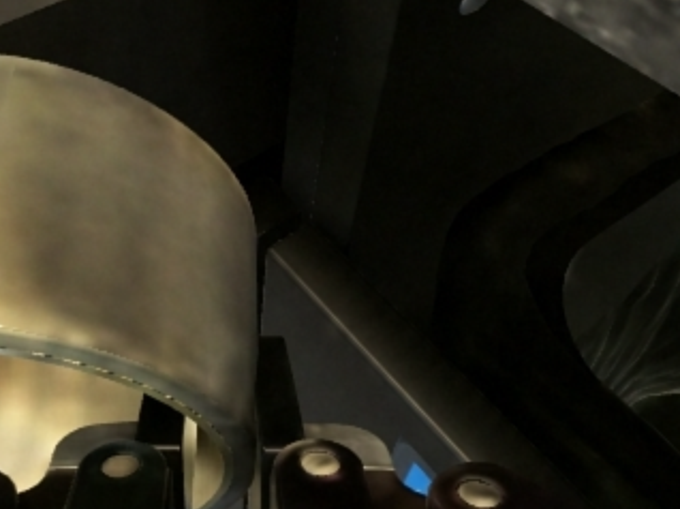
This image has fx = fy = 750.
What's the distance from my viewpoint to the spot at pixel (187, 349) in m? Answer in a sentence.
Its depth is about 0.102 metres.
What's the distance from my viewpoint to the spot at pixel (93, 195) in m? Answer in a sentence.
Its depth is about 0.102 metres.
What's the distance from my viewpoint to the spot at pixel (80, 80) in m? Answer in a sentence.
Its depth is about 0.112 metres.
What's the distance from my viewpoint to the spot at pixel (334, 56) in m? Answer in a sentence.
Its depth is about 0.208 metres.
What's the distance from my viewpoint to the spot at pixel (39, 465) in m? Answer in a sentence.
Its depth is about 0.152 metres.
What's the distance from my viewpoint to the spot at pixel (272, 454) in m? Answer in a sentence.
Its depth is about 0.106 metres.
